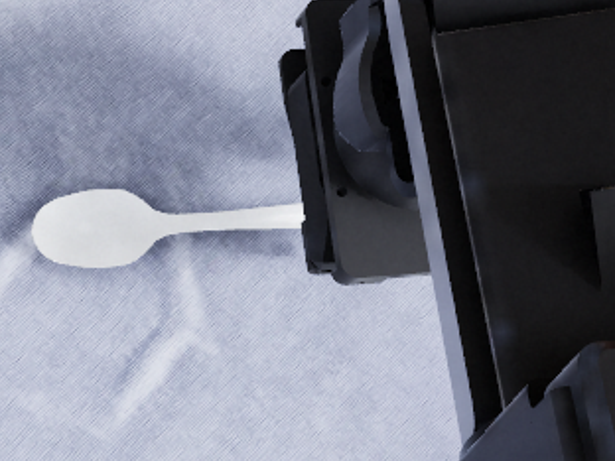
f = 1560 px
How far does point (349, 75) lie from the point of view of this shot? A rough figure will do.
0.51 m or so.
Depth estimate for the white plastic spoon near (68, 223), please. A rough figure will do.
The white plastic spoon near (68, 223) sits about 0.63 m away.
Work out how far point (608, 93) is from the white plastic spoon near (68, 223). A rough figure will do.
That's roughly 0.30 m.
